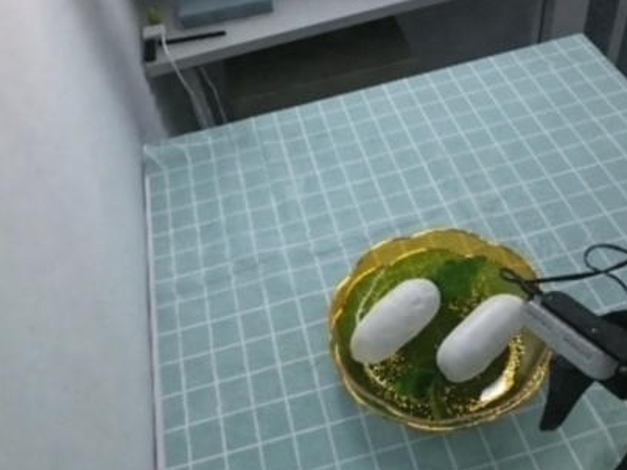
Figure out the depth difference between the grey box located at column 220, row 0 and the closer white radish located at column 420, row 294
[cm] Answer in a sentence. The grey box located at column 220, row 0 sits 73.4 cm further back.
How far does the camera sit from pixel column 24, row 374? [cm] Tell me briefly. It's 46.4 cm away.
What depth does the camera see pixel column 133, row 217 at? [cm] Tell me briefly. Close to 91.6 cm.
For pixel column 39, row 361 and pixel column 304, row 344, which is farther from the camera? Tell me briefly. Pixel column 304, row 344 is the farther one.
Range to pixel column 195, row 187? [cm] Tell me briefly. The camera is 99.3 cm from pixel column 195, row 187.
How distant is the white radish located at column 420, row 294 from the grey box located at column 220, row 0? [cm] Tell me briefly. Approximately 98.4 cm.
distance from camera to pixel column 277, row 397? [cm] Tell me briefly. The camera is 70.1 cm from pixel column 277, row 397.
